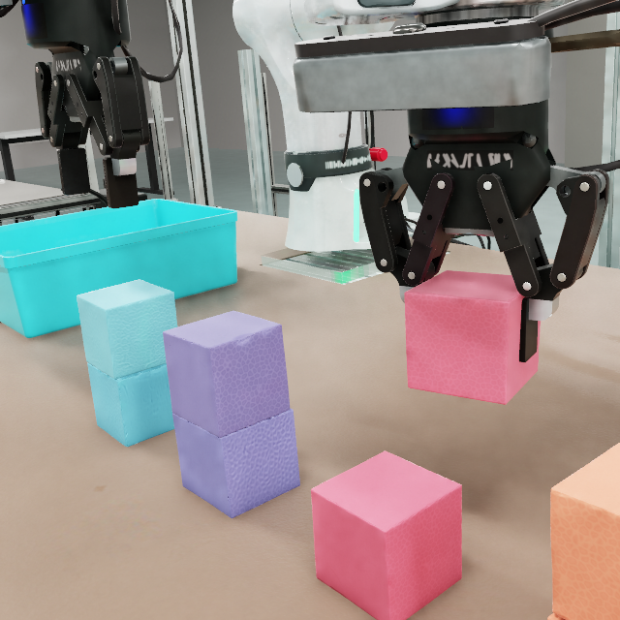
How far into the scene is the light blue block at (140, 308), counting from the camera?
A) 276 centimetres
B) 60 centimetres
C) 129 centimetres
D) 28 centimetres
B)
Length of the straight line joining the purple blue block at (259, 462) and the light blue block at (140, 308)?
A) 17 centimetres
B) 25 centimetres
A)
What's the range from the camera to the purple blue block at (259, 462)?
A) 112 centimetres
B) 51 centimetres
B)
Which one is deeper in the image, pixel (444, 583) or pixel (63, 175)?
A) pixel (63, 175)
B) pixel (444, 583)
A)
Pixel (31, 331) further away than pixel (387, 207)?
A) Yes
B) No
A)
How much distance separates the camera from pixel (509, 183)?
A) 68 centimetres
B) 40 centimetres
B)
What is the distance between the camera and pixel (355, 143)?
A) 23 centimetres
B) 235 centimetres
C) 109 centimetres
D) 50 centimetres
C)
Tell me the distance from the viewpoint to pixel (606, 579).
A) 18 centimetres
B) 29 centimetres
B)
